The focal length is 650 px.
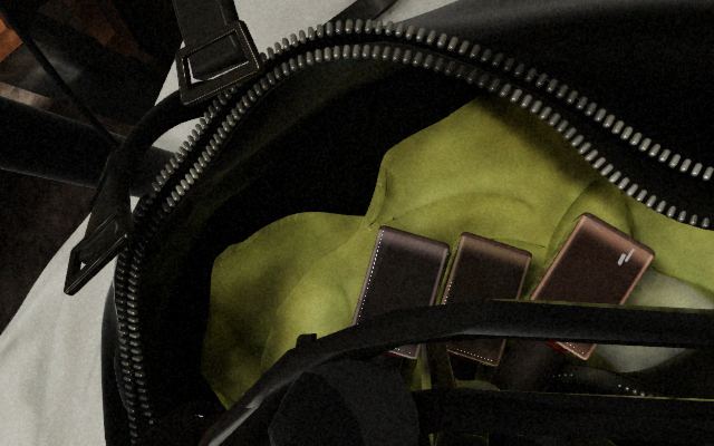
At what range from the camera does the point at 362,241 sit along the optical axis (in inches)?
10.52

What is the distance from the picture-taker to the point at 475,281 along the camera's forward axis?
236 millimetres

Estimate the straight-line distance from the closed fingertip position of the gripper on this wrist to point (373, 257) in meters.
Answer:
0.040

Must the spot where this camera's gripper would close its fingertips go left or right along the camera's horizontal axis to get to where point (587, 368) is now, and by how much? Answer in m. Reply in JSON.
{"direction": "right", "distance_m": 0.075}

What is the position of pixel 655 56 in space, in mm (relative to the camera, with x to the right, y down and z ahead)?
(60, -34, 132)

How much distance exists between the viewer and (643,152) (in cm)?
14.8

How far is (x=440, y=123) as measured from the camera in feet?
0.906

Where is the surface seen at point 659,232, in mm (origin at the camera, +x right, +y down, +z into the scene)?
(107, 3, 231)

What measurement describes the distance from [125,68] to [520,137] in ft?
3.841

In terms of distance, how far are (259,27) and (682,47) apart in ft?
0.924

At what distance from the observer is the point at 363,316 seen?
23.5 cm

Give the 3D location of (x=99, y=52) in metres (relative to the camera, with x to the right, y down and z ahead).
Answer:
(-0.486, -0.322, 1.235)

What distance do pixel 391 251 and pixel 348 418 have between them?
6.37 inches

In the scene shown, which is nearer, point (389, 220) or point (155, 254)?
point (155, 254)

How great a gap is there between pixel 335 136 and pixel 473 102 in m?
0.067

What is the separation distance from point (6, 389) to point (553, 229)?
1.201 ft

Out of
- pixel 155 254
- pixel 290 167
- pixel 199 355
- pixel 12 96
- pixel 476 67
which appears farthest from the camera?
pixel 12 96

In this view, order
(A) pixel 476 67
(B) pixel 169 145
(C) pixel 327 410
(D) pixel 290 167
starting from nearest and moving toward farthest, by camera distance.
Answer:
(C) pixel 327 410 < (A) pixel 476 67 < (D) pixel 290 167 < (B) pixel 169 145

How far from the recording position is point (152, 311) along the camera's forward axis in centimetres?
29.3

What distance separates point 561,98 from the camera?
0.147 m

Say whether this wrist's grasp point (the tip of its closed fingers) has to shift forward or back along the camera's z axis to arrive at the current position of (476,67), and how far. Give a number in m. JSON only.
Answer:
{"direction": "back", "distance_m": 0.067}

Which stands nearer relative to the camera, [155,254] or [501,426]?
[501,426]

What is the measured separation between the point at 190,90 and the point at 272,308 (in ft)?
0.491

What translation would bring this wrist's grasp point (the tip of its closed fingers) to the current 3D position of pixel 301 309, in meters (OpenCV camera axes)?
(-0.027, -0.011, 0.051)

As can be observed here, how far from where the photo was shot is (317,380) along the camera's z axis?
0.080 meters

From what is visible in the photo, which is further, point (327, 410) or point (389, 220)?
point (389, 220)

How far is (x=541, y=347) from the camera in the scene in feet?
0.735
